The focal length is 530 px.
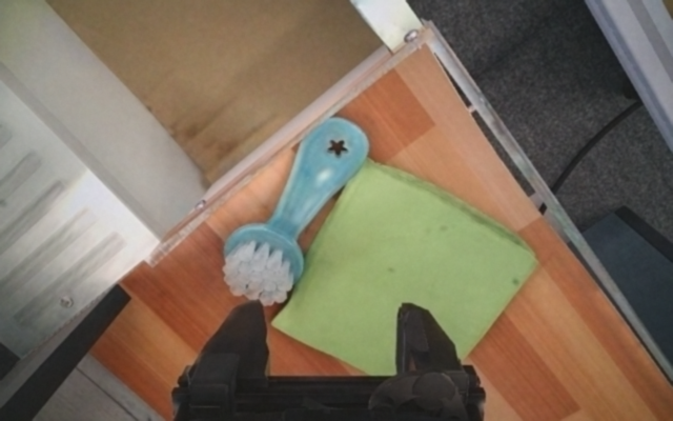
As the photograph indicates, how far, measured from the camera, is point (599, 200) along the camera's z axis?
80.0 cm

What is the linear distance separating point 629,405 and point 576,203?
0.56 meters

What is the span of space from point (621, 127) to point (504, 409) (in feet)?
1.97

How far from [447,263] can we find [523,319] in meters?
0.06

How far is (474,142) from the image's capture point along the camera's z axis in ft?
0.80

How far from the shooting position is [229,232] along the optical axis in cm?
26.7

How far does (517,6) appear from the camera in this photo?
0.71m

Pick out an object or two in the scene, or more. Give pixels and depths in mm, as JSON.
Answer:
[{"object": "light blue brush", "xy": [270, 269], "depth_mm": 244}]

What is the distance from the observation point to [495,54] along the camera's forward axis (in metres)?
0.73

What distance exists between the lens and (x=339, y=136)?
234 millimetres

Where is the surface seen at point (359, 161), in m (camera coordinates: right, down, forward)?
(0.010, -0.022, 0.242)

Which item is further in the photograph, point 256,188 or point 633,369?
point 633,369

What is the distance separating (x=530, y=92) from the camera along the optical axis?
0.75 metres

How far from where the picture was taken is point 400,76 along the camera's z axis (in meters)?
0.24

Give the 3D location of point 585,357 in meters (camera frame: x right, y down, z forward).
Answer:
(0.133, 0.079, 0.285)

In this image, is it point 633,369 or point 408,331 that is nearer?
point 408,331

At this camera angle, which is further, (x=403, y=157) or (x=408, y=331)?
(x=403, y=157)

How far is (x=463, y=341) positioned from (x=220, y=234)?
138 mm
